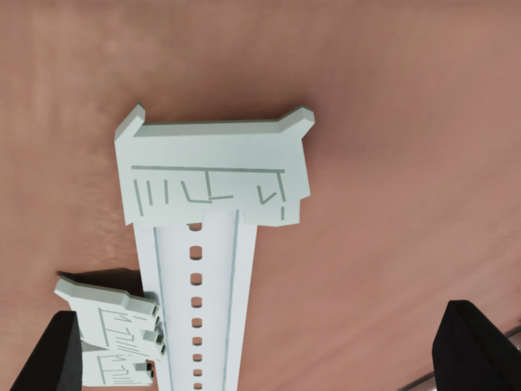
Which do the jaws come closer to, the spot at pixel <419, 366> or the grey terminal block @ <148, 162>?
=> the grey terminal block @ <148, 162>
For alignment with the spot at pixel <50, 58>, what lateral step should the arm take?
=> left 41 mm
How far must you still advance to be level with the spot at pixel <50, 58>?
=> 67 mm
